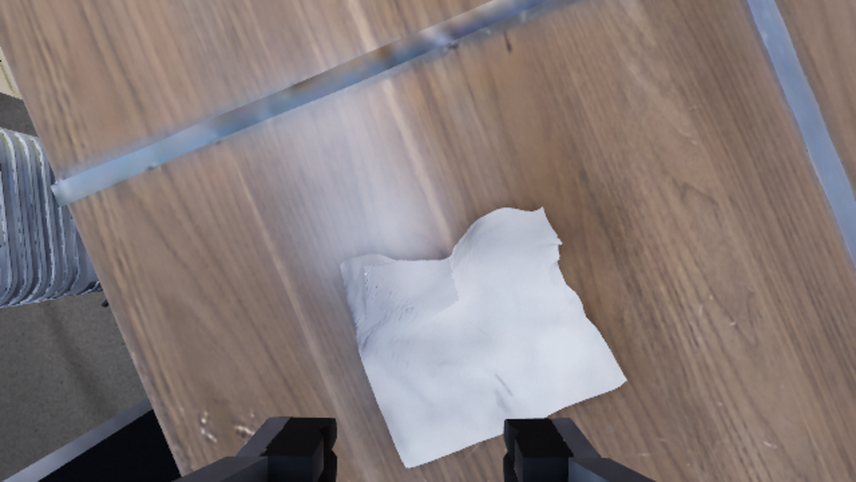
Measure how far the white tissue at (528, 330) is from the gripper's fingertips.

Approx. 16.2 cm

In the wrist view, how should the gripper be shifted to sit in line with the surface at (573, 216)?

Right by 9.5 cm; up by 6.1 cm

Where is the surface at (294, 208) vertically relative to where my hand is pointing, in the wrist camera image?

Up by 6.6 cm

What lateral correction lines the TCP up with the surface at (294, 208)?

Left by 8.4 cm

Hand frame: the surface at (75, 127)'s up/down offset from the tool axis?

Up by 11.7 cm

What distance along the pointing axis separates the jaws from the surface at (573, 216)?

Approx. 15.2 cm

From the fingertips, how far forward (along the gripper axis) is the surface at (294, 208)?

Approx. 15.0 cm

Gripper needs to go left or right to reach the surface at (75, 127)?

Left

